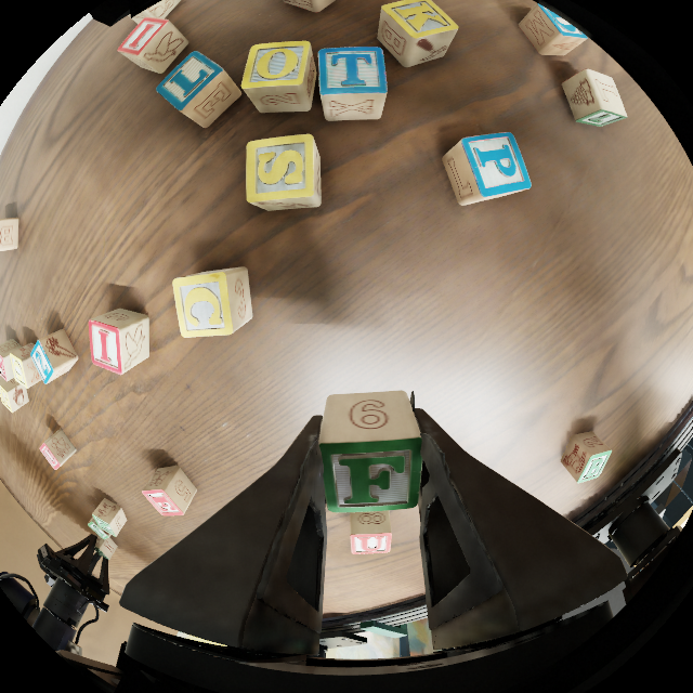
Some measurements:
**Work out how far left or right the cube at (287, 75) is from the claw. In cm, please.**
3.5 cm to the left

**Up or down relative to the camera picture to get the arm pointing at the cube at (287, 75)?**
Up

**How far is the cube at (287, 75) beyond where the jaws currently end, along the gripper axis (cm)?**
6.3 cm

